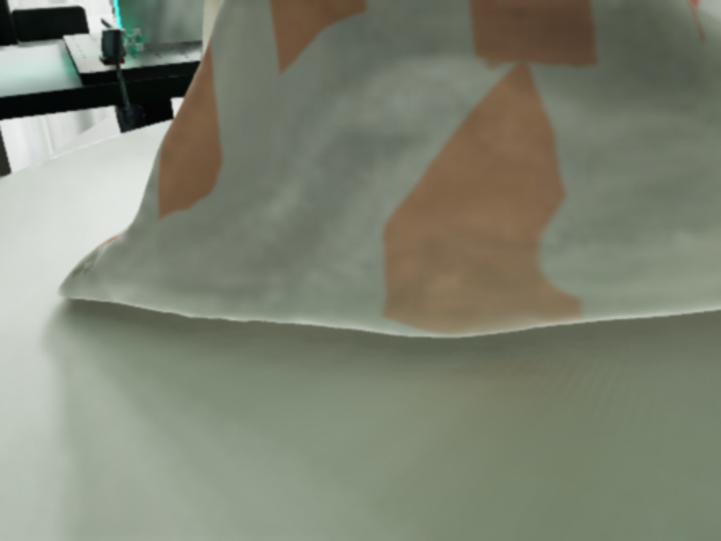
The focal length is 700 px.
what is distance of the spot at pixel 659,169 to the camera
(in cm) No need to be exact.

20 centimeters

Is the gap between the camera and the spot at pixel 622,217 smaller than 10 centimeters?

no

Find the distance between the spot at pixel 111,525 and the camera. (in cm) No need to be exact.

18 centimeters

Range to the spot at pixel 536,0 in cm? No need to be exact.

20 centimeters

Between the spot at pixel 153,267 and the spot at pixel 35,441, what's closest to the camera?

the spot at pixel 35,441

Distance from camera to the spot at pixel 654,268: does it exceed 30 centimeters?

no

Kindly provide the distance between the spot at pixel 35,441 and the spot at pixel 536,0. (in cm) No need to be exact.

20 centimeters

